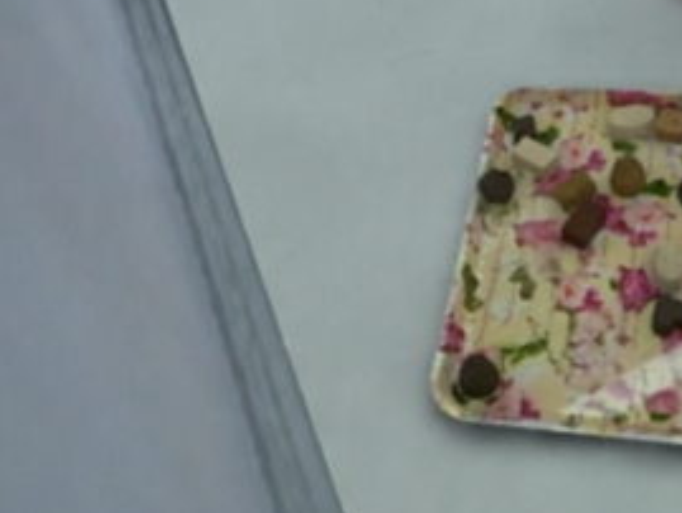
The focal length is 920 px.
Say the depth of the flower patterned tray at <576, 359>.
[a] 24.0 in [b] 46.1 in

a

How far back from the lens is the point at <680, 275>?
[a] 24.0 in [b] 14.9 in [c] 9.3 in

a

How far into the scene is the point at <160, 399>, counting from the camera?
[a] 19.1 in [b] 28.0 in [c] 13.1 in

a

Depth of the point at <462, 232> from the viewer?
[a] 12.9 in [b] 27.5 in

b

